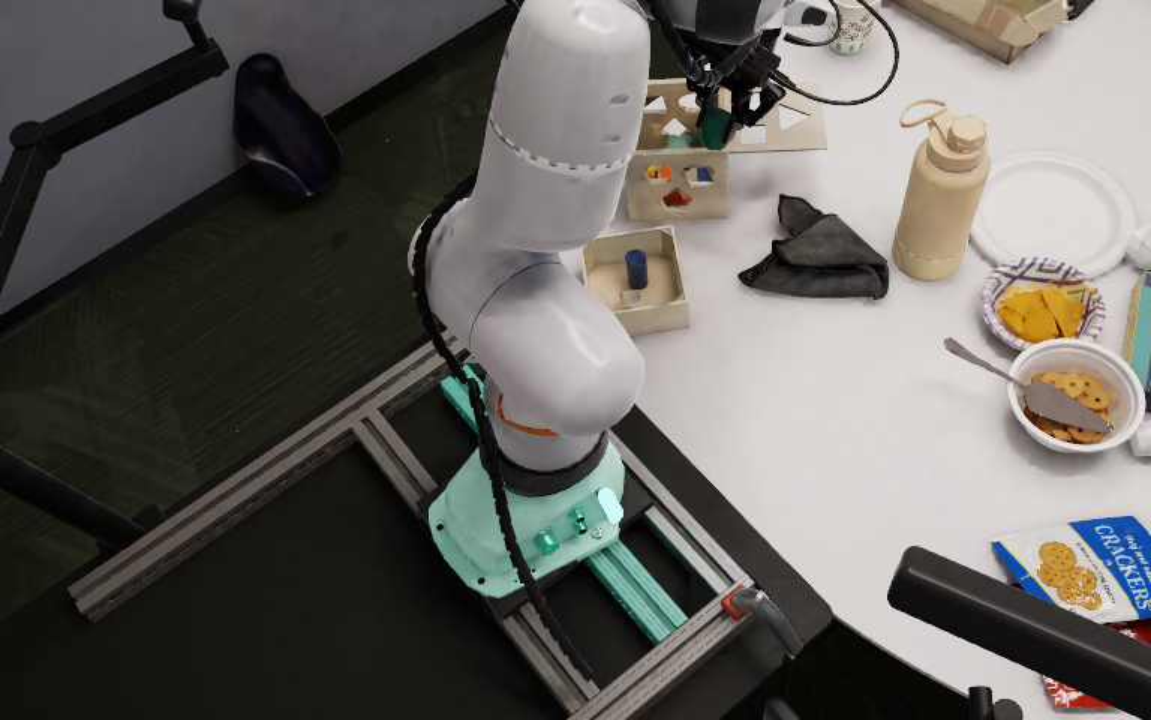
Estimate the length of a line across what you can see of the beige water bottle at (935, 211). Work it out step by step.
Actual span ≈ 8.7 cm
Endpoints: (903, 203), (972, 220)
Apparent span = √((972 - 903)² + (220 - 203)²) = 71 px
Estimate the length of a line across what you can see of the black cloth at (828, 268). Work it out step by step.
Actual span ≈ 16.8 cm
Endpoints: (772, 241), (885, 295)
Apparent span = √((885 - 772)² + (295 - 241)²) = 125 px
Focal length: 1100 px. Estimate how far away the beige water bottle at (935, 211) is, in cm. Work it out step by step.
Distance from the camera = focal length · actual span / apparent span = 1100 · 8.7 / 71 = 134.8 cm
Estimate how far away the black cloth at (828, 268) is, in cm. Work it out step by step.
Distance from the camera = focal length · actual span / apparent span = 1100 · 16.8 / 125 = 147.8 cm
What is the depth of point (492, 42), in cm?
289.4
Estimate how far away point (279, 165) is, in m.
2.53
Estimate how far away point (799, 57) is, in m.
1.73
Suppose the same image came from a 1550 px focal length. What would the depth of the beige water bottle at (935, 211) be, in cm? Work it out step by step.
Distance from the camera = focal length · actual span / apparent span = 1550 · 8.7 / 71 = 189.9 cm
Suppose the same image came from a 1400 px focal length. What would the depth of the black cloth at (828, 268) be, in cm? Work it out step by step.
Distance from the camera = focal length · actual span / apparent span = 1400 · 16.8 / 125 = 188.2 cm
